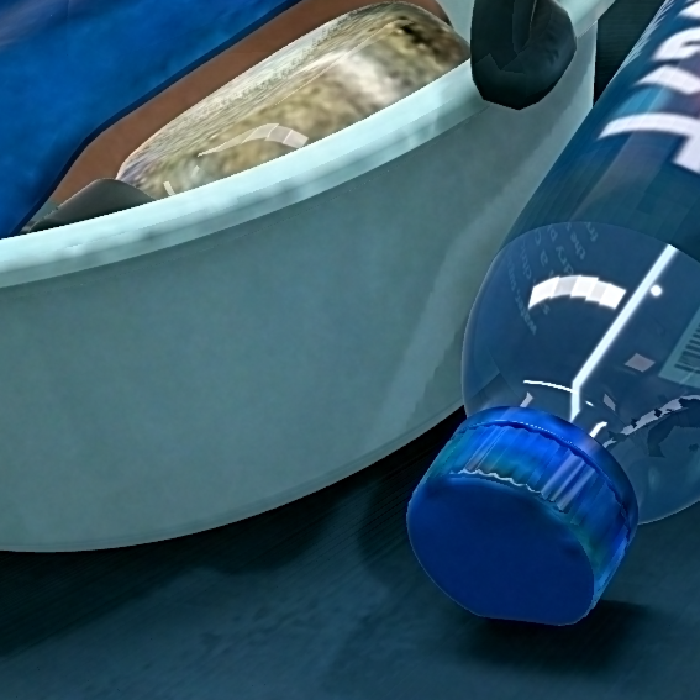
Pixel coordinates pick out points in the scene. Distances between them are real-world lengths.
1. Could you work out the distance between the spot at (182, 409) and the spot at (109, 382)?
Roughly 17mm
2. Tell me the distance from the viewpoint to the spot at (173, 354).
Roughly 721mm
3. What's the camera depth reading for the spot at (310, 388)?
Roughly 740mm
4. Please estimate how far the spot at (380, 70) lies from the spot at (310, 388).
Roughly 68mm
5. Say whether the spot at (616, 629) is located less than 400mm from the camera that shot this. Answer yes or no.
No
